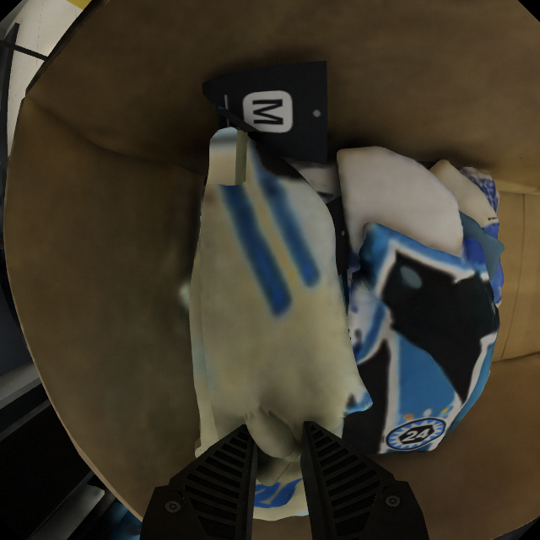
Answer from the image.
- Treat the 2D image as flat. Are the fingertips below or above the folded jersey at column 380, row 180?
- Below.
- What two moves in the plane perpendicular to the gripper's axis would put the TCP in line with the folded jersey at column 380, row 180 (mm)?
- 81 millimetres right; 139 millimetres up.
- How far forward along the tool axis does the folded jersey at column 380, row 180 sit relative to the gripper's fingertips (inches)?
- Around 3.5 inches.
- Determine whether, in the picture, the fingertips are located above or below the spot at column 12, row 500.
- Above.
